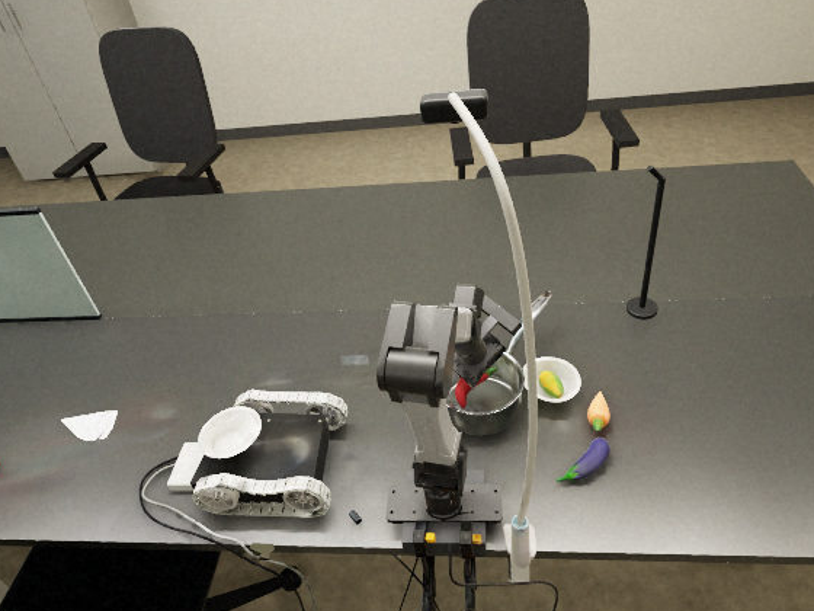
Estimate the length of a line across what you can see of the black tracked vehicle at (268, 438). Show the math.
Physical span ≈ 23.8 cm
Edges: (265, 516), (271, 391)
Span in the image = √((271 − 265)² + (516 − 391)²) = 125 px
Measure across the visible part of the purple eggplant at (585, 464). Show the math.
Physical span ≈ 10.2 cm
Edges: (570, 481), (607, 441)
Span in the image = √((607 − 570)² + (481 − 441)²) = 54 px
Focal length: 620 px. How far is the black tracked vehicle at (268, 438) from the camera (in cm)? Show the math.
Distance = focal length × physical span ÷ span in the image = 620 × 23.8 ÷ 125 = 118.0 cm
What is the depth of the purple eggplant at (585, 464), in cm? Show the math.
Distance = focal length × physical span ÷ span in the image = 620 × 10.2 ÷ 54 = 117.1 cm
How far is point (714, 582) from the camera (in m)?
1.676
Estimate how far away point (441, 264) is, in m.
1.681
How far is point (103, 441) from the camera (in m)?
1.335
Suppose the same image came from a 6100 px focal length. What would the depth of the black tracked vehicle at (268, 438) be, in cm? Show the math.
Distance = focal length × physical span ÷ span in the image = 6100 × 23.8 ÷ 125 = 1161.4 cm
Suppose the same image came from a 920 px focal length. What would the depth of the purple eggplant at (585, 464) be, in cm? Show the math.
Distance = focal length × physical span ÷ span in the image = 920 × 10.2 ÷ 54 = 173.8 cm
